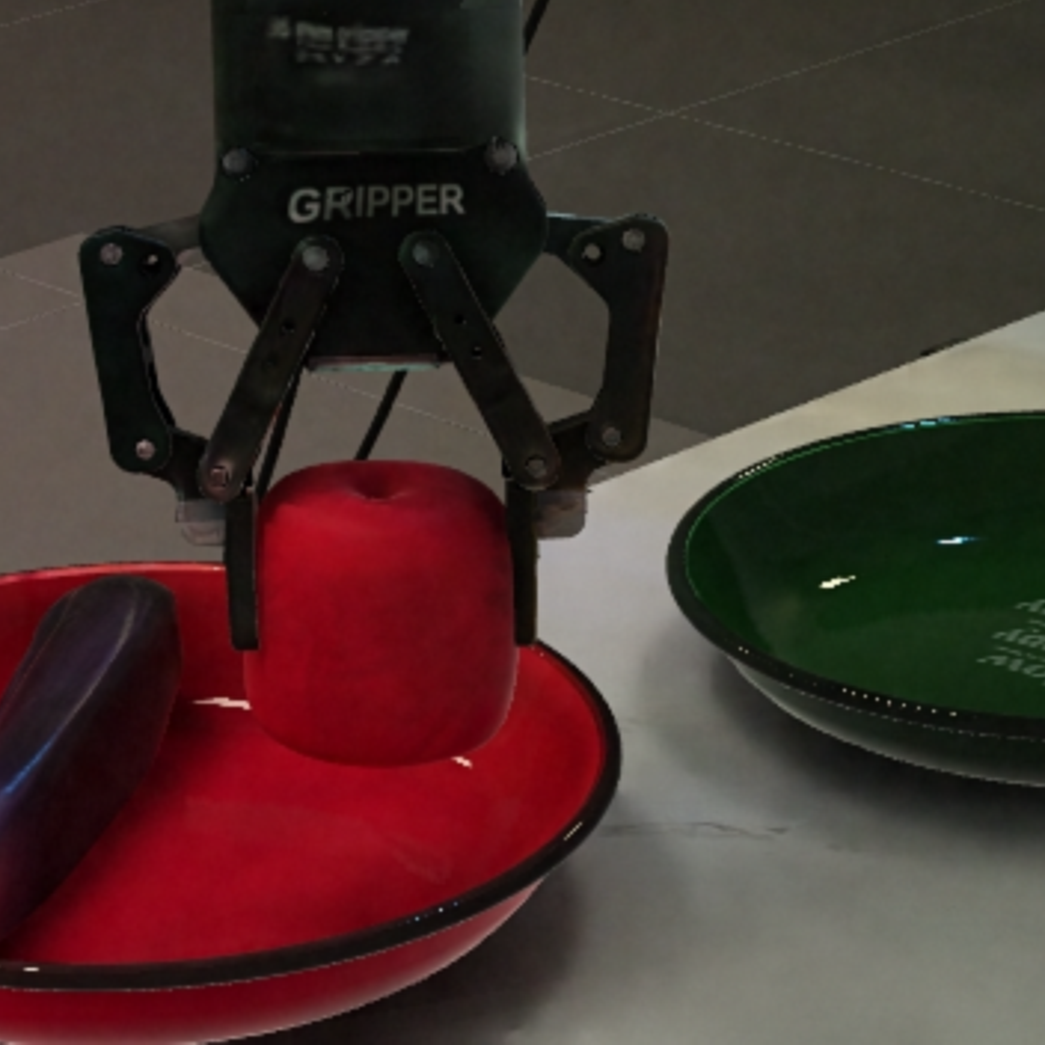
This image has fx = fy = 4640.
[request] Estimate the red apple's real width, not how big it looks in the image.
[reply] about 62 millimetres
[request] Find the depth of the red apple.
[reply] about 1095 millimetres
